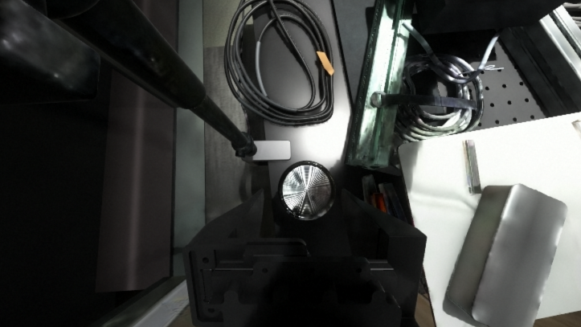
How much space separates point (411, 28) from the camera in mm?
209

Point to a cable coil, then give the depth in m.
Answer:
[307, 10], 0.279 m

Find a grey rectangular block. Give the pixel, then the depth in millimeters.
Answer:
(519,214), 155 millimeters

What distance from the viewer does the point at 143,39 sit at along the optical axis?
0.065 meters

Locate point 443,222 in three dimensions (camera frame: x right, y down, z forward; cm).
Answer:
(16.1, 6.2, 18.3)

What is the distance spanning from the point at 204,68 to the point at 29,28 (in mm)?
1523

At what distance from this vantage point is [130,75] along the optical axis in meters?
0.910

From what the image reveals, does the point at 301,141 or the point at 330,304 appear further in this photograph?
the point at 301,141

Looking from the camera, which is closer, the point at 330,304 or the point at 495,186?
the point at 330,304

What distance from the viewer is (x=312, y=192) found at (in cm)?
17.7

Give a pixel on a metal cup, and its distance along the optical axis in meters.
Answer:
(304, 189), 0.178 meters

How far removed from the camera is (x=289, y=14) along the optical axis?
28.7 cm

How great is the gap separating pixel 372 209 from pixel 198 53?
1614 mm

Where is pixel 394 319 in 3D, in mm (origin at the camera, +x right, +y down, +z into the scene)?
(44, 65, 73)

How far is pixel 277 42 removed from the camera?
281mm

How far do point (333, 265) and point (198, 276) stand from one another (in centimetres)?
6.8

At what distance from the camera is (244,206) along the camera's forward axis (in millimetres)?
129

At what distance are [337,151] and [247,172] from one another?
0.980 meters

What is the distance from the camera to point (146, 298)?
2.855 ft

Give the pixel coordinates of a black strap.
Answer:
(447, 101)

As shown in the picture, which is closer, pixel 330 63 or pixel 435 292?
pixel 435 292
